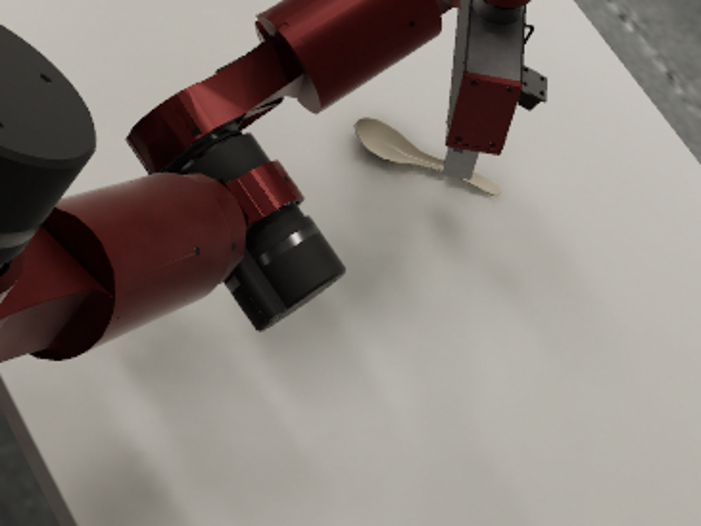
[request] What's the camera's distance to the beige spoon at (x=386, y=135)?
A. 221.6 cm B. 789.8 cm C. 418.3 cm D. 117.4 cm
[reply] D. 117.4 cm
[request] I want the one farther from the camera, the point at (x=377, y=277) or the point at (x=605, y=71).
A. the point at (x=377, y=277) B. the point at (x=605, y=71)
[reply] B. the point at (x=605, y=71)
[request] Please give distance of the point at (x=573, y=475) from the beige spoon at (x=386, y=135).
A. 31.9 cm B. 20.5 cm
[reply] A. 31.9 cm
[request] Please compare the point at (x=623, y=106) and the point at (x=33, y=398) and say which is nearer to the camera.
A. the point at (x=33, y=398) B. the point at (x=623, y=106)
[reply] A. the point at (x=33, y=398)
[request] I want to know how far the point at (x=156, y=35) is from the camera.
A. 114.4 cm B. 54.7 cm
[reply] A. 114.4 cm
